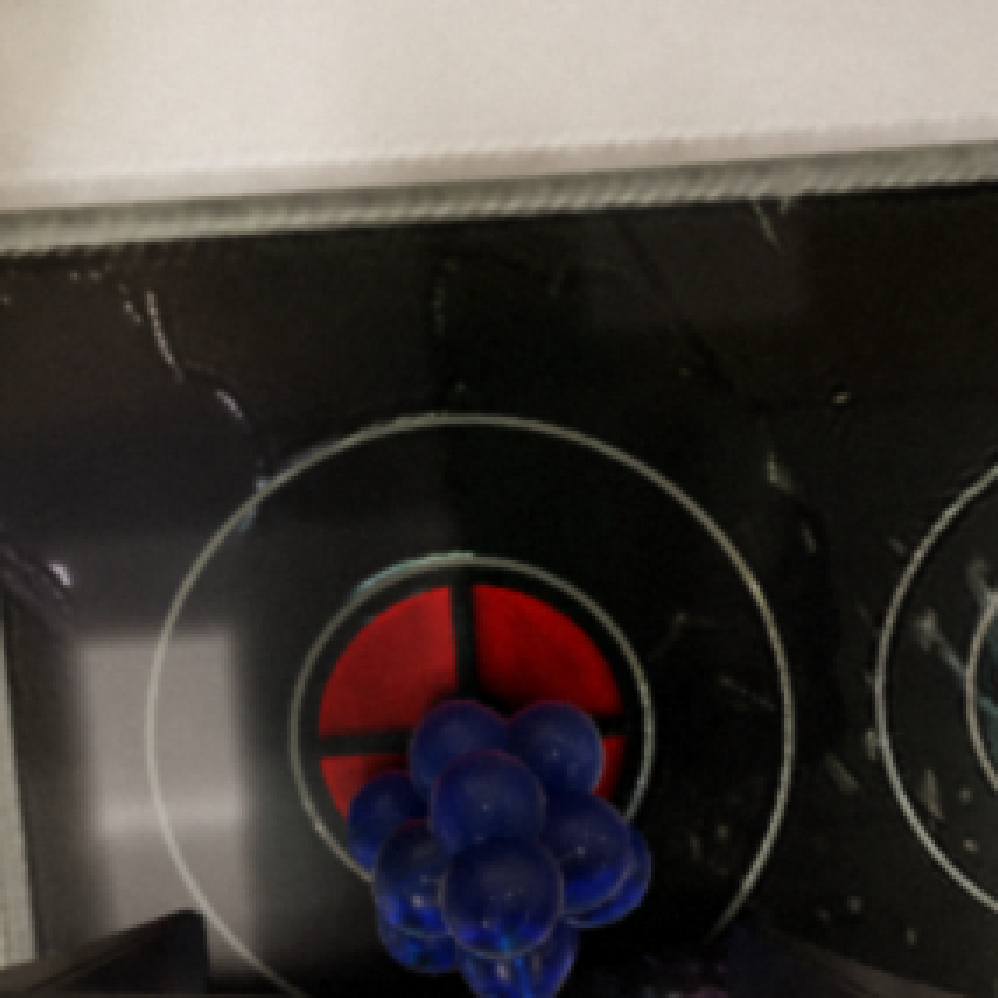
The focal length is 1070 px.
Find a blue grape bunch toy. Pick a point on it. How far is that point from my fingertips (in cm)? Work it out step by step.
Where the fingertips would meet: at (468, 941), depth ~ 14.9 cm
Blue grape bunch toy: at (456, 859), depth ~ 15.3 cm
Ahead = object depth - fingertip depth = 15.3 - 14.9 = 0.4 cm
Right of the fingertips ~ -0.2 cm
Down from the fingertips ~ -1.0 cm
Distance = sqrt(ahead**2 + right**2 + down**2) = sqrt(0.4**2 + (-0.2)**2 + (-1.0)**2) = 1.1 cm
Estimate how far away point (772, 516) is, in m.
0.176
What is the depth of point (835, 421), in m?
0.175
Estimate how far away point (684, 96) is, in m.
0.175
